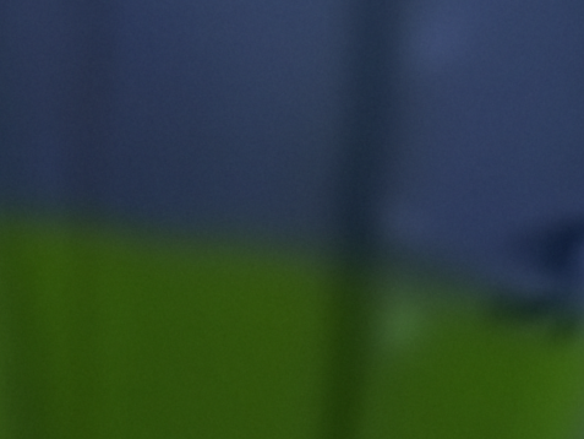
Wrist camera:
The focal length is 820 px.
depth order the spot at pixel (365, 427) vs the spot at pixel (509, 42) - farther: the spot at pixel (365, 427)
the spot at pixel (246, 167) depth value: 6.8cm
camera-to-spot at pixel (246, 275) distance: 7.4cm
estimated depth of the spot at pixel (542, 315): 7.0cm
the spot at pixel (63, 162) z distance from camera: 7.1cm
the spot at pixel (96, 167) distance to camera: 7.1cm
